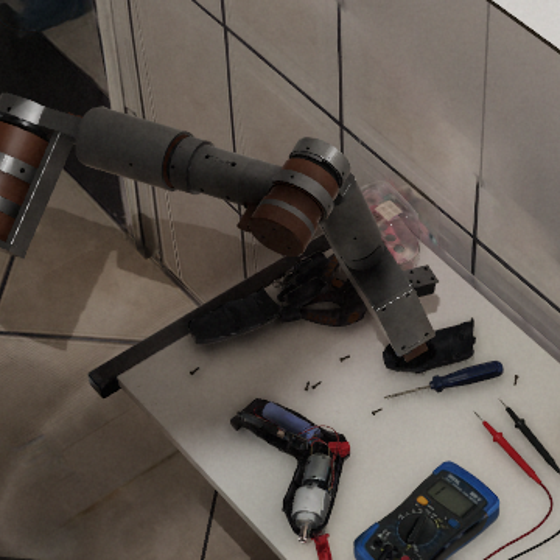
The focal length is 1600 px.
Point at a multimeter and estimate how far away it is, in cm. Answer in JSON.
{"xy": [434, 504], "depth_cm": 160.7}
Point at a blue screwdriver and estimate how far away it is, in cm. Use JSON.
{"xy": [483, 375], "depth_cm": 173.9}
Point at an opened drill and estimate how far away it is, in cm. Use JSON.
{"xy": [310, 517], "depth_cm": 159.3}
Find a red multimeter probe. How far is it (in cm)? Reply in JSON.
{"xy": [526, 467], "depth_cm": 166.8}
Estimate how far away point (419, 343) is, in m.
1.602
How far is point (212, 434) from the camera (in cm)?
169.5
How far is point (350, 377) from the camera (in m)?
1.751
